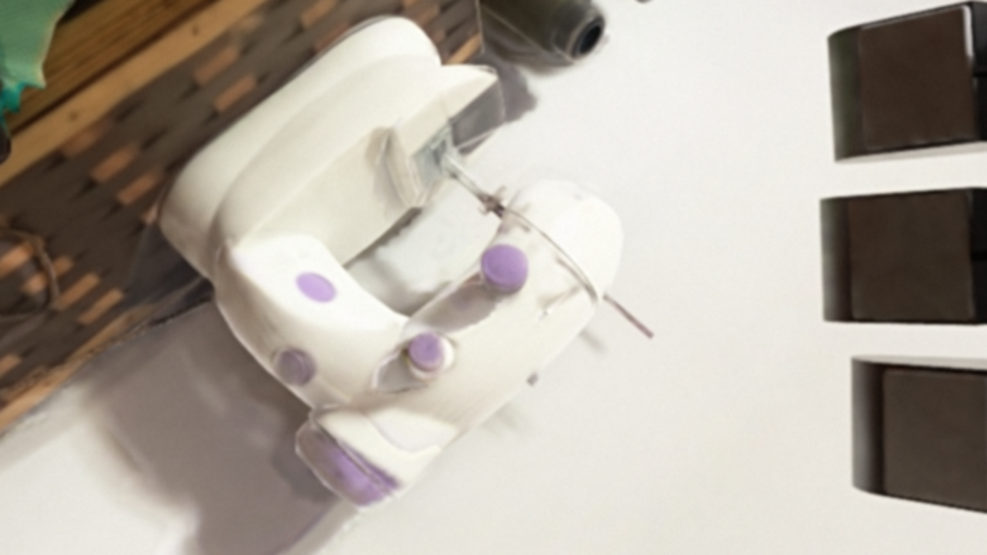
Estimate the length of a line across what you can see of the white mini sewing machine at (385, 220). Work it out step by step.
Physical size ≈ 20.9 cm
Endpoints: (295, 77), (501, 405)
Size in pixels = √((501 − 295)² + (405 − 77)²) = 387 px
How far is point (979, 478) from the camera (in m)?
0.138
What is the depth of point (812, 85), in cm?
56.8
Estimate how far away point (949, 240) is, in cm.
14.4
